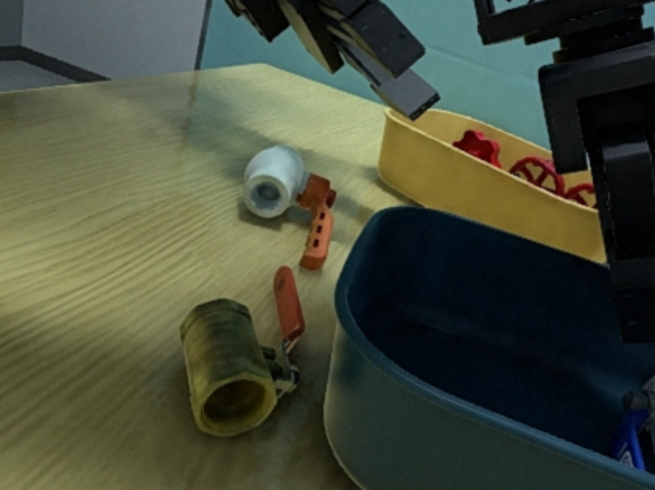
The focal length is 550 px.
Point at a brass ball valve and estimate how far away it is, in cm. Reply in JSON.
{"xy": [252, 377], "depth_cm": 20.2}
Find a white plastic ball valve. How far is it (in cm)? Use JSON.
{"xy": [280, 187], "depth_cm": 37.2}
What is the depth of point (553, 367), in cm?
31.4
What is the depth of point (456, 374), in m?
0.286
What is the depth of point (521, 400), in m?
0.281
